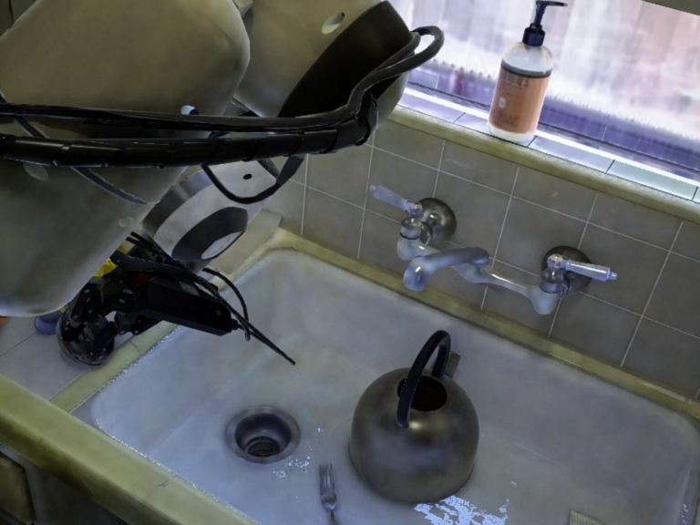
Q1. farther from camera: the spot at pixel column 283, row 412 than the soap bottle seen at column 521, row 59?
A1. yes

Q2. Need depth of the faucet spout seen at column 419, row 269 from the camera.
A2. 91.2 centimetres

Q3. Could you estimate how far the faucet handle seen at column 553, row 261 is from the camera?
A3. 96.8 centimetres

